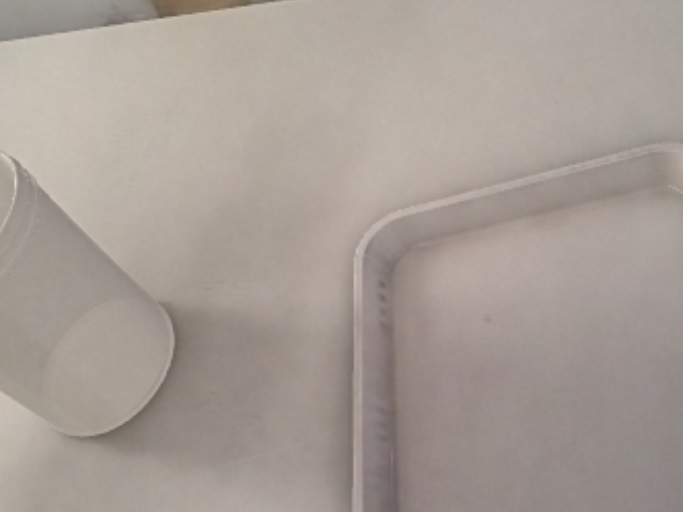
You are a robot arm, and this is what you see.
camera range to the spot at column 210, row 430:
46 cm.
the plastic cup at column 105, row 354 depth (from camera):
45 cm.
point-to-point distance the plastic cup at column 105, row 354–the spot at column 498, row 455:
20 cm.
the spot at column 260, row 243 z distance from camera:
53 cm.
